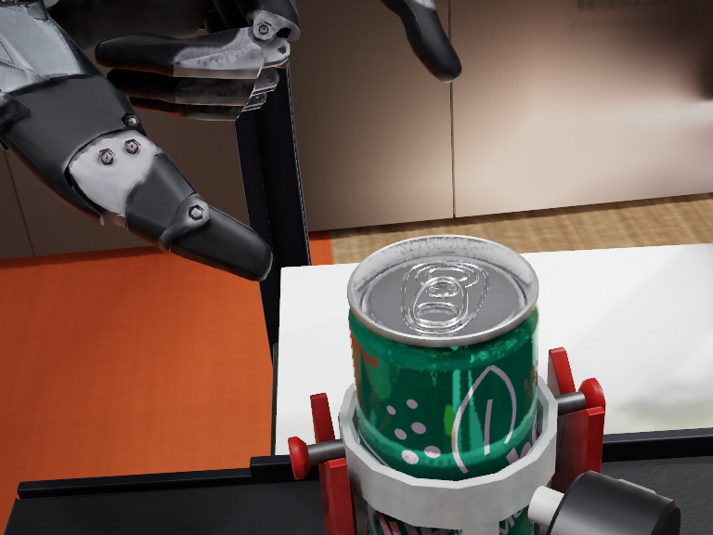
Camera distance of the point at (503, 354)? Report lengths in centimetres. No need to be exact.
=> Close to 26 centimeters.
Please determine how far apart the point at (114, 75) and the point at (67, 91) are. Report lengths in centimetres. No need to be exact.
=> Around 4 centimeters.
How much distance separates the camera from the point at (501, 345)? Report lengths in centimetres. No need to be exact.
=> Estimated at 26 centimeters.
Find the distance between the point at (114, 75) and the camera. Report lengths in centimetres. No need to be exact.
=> I'd say 30 centimeters.
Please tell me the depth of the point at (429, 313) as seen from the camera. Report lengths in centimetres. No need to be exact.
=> The camera is 27 centimeters from the point at (429, 313).
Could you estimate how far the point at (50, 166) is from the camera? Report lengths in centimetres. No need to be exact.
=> Maybe 25 centimeters.
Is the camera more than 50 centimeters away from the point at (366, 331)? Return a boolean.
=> false
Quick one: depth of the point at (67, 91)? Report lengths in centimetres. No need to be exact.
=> Close to 26 centimeters.
